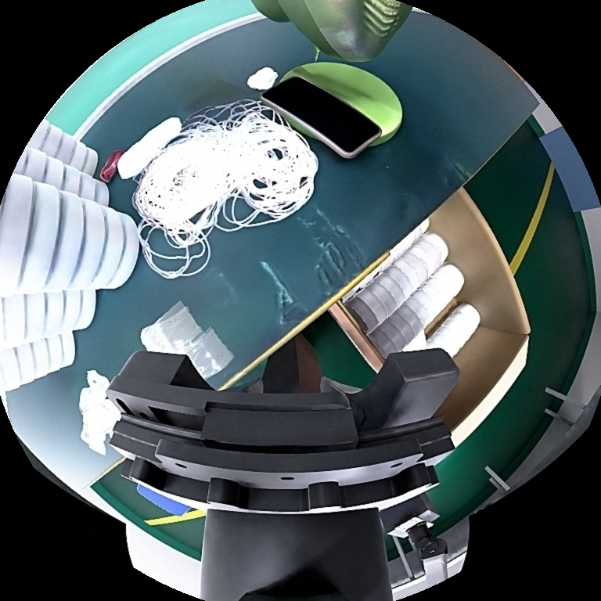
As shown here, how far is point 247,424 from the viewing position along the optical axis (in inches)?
1.39

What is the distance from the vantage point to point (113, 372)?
0.25 metres

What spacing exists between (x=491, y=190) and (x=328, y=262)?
5.678ft

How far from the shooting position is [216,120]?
0.756 ft

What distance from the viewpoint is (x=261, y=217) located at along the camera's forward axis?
9.74 inches

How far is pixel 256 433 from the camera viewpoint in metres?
0.03

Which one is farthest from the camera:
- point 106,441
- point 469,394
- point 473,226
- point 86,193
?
point 469,394

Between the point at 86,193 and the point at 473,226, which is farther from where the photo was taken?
the point at 473,226

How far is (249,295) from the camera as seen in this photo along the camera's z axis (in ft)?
0.83

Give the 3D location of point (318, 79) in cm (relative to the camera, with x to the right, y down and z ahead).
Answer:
(2.9, -34.5, 21.2)

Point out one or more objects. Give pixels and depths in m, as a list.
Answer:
- plastic-wrapped cylinder (421, 265): 0.543 m
- black phone (318, 117): 0.211 m

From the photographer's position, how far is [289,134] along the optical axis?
22.6cm

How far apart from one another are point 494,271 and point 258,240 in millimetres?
620

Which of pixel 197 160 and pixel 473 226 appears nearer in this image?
pixel 197 160

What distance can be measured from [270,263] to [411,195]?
0.22 metres

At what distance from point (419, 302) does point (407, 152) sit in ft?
1.47

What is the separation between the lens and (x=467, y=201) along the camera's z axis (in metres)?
0.39

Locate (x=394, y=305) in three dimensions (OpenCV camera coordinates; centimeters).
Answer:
(26.5, 1.4, 57.2)
